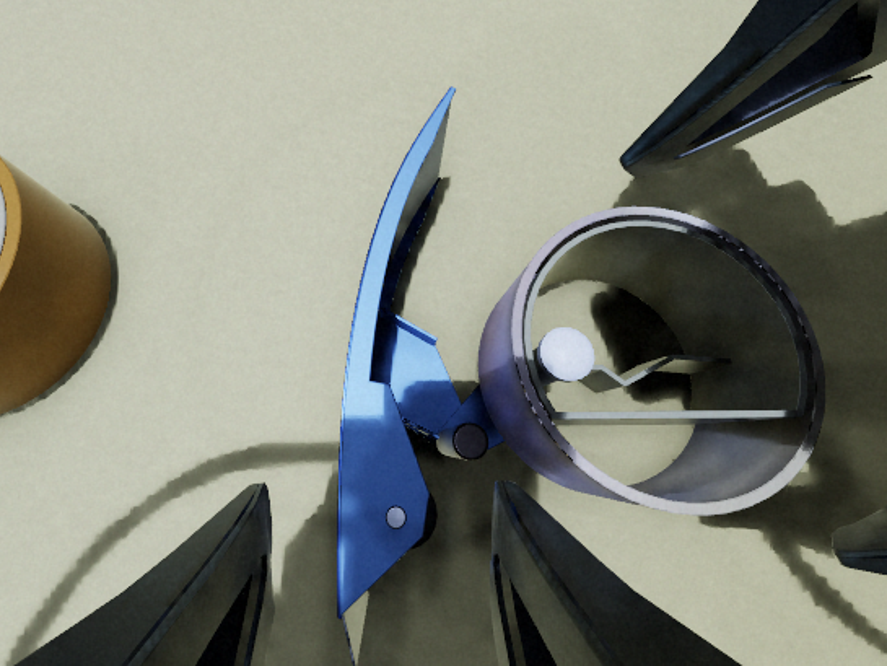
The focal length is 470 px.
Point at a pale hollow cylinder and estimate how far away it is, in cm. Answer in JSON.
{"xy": [764, 450], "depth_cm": 12.7}
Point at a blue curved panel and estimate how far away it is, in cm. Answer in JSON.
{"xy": [399, 513], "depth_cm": 10.7}
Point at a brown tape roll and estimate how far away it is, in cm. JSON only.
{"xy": [51, 298], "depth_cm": 15.3}
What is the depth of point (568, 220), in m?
0.192
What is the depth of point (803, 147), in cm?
20.3
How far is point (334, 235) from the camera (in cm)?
19.1
